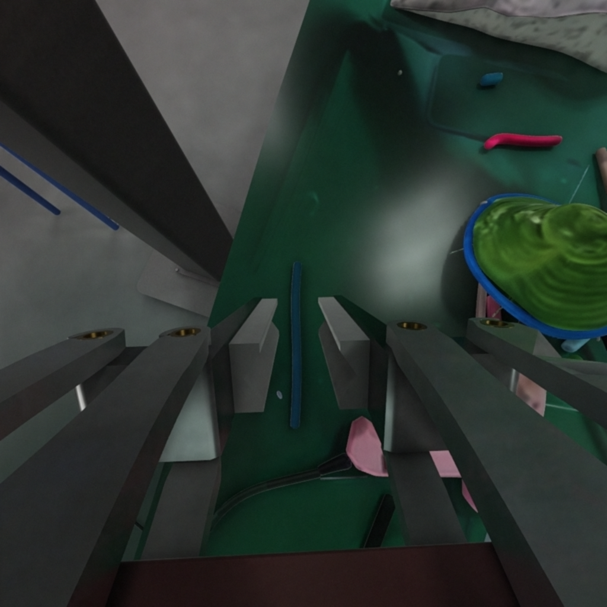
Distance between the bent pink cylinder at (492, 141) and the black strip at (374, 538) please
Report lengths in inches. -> 12.0 inches
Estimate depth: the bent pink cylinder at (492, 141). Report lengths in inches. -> 8.0 inches
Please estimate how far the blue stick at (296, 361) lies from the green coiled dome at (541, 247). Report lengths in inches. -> 6.8 inches
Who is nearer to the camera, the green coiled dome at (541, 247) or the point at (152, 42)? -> the green coiled dome at (541, 247)
